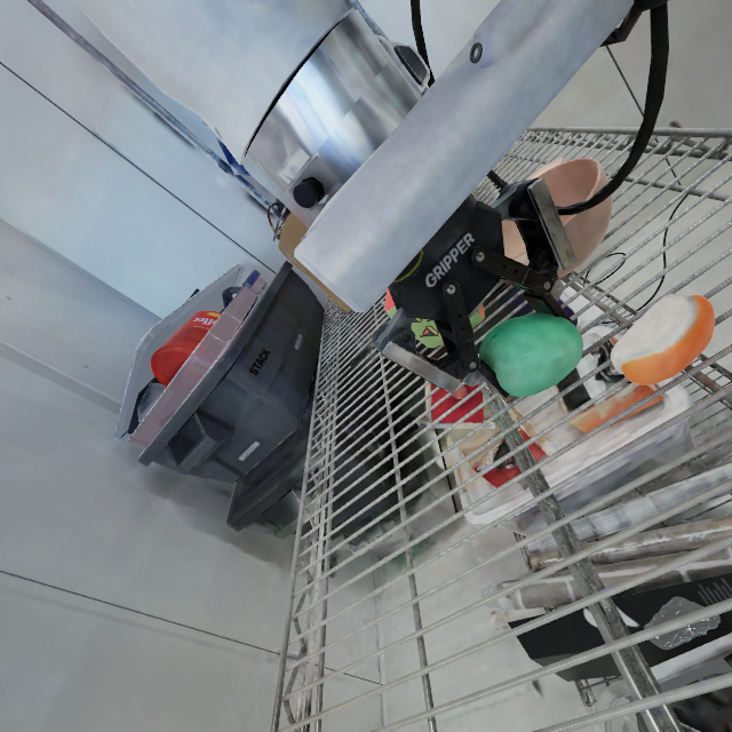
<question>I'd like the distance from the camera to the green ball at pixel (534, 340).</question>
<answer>0.245 m</answer>
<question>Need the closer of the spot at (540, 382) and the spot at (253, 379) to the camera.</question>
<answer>the spot at (540, 382)</answer>
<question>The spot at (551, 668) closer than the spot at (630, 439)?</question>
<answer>yes</answer>
